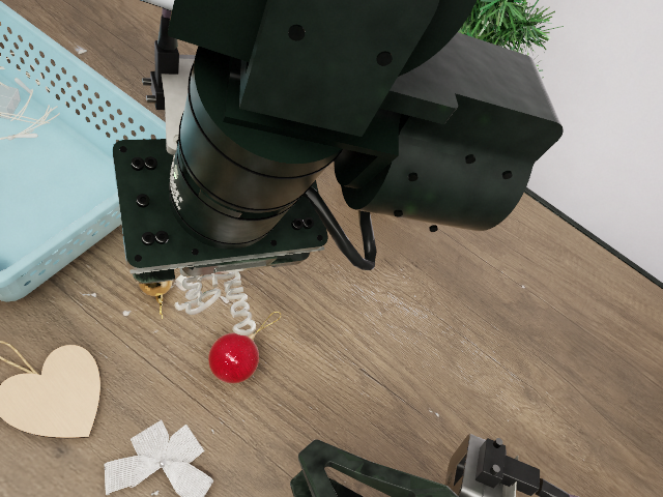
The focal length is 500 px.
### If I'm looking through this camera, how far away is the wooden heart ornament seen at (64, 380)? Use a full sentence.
In camera coordinates, the wooden heart ornament seen at (64, 380) has a depth of 40.9cm.

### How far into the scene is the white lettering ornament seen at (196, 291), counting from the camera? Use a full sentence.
The camera sees the white lettering ornament seen at (196, 291) at a depth of 32.3cm.

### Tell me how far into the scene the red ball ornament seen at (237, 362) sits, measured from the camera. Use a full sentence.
Along the camera's viewing axis, the red ball ornament seen at (237, 362) is 42.5cm out.

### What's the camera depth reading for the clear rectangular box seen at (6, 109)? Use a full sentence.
From the viewpoint of this photo, the clear rectangular box seen at (6, 109) is 51.4cm away.

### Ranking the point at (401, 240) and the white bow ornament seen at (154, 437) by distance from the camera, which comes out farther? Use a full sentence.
From the camera's viewpoint, the farther of the point at (401, 240) and the white bow ornament seen at (154, 437) is the point at (401, 240).

